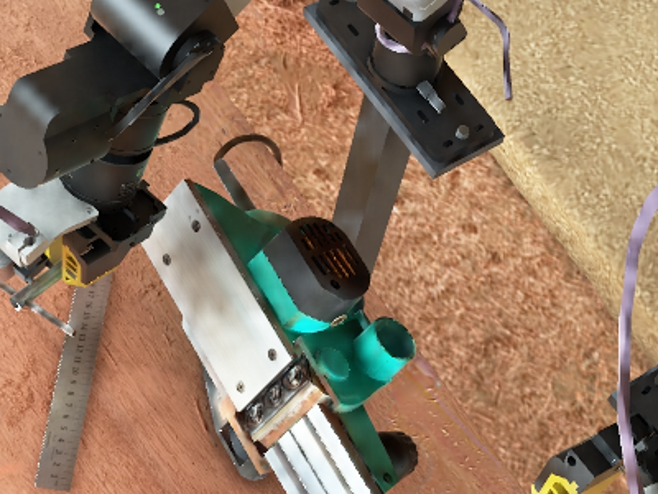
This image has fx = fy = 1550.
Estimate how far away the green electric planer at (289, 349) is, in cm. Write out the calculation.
Actual span: about 14.4 cm
Edges: (209, 396), (365, 307)
Span in pixels = sqrt((365 - 209)^2 + (396 - 307)^2) = 180 px
Distance from the camera = focal length * actual span / span in pixels = 1550 * 14.4 / 180 = 124.0 cm
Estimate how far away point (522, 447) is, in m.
2.047
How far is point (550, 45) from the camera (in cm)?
224.5
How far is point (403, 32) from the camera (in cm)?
128.8
